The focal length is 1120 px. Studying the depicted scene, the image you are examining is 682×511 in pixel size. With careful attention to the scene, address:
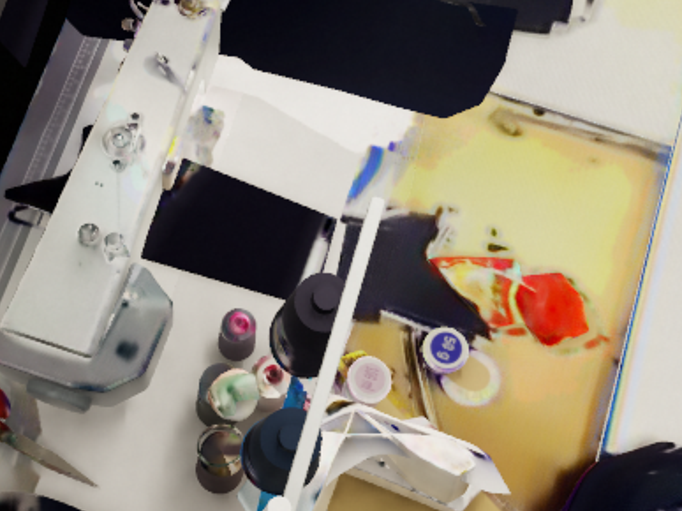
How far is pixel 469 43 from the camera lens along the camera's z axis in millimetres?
1732

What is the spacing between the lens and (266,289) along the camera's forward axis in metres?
1.572

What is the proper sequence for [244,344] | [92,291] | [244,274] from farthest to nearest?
[244,274] → [244,344] → [92,291]

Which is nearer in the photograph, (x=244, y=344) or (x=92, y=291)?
(x=92, y=291)

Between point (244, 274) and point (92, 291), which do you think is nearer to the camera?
point (92, 291)

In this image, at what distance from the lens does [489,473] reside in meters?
1.359

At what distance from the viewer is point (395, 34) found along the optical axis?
1.720m

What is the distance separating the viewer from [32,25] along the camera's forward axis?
1641 millimetres

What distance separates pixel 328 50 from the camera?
1.700 meters

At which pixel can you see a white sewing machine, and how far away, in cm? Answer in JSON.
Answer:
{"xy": [155, 106], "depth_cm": 139.8}

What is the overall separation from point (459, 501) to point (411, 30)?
70.9 cm

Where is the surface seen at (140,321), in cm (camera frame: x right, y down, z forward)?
(-24.0, 7.9, 132.8)

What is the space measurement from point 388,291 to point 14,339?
0.542 meters

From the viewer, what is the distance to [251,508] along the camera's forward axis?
1.285 meters

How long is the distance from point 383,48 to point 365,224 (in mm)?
854

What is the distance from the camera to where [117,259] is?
133.4cm

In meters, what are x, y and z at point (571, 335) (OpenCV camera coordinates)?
(0.320, 0.111, 1.600)

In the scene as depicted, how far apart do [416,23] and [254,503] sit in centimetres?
80.6
